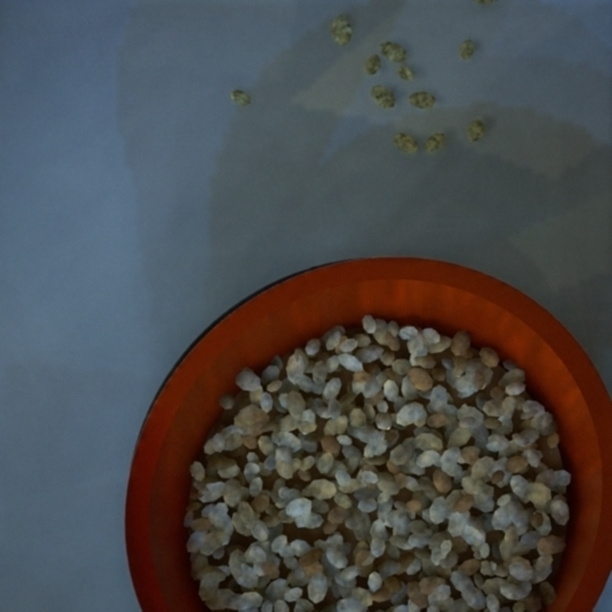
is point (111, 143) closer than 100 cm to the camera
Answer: yep
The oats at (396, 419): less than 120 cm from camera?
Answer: yep
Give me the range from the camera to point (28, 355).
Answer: 63.8 cm
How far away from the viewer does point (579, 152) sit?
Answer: 64.5 cm
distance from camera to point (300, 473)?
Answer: 57.4 cm
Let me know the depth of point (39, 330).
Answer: 63.9 cm
